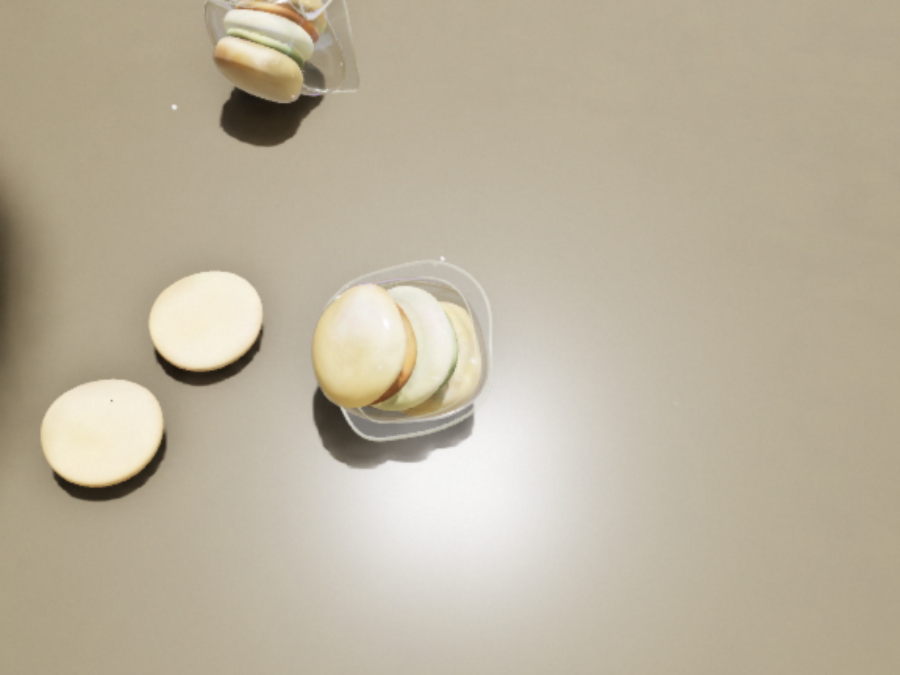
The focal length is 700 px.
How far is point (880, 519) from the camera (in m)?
0.139
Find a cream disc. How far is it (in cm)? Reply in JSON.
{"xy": [72, 432], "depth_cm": 13.9}
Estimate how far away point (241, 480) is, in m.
0.143
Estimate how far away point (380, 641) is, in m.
0.128
